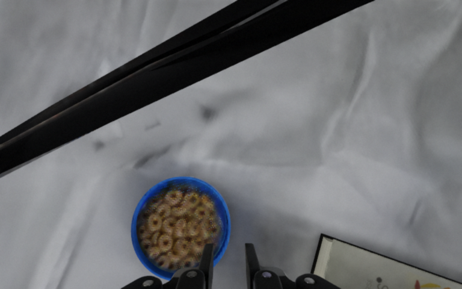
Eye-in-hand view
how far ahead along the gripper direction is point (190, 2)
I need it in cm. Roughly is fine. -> Around 9 cm forward.
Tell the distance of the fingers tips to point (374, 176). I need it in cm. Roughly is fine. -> Around 21 cm to point (374, 176).
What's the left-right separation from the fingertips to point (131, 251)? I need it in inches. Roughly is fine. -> 5 in left.
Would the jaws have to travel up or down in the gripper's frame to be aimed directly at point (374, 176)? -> Go up.
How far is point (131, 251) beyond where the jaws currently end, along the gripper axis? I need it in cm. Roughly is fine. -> Still 9 cm.
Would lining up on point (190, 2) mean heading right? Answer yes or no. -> No
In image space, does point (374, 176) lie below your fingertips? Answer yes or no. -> No.
